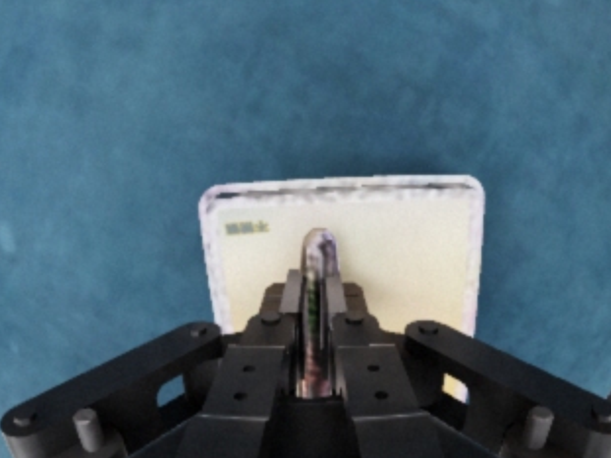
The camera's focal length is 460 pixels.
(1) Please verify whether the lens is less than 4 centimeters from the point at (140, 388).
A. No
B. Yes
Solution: A
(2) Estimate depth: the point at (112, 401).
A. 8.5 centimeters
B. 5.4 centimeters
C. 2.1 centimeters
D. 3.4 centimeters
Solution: A
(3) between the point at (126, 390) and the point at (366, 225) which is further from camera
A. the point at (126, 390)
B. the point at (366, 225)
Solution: B
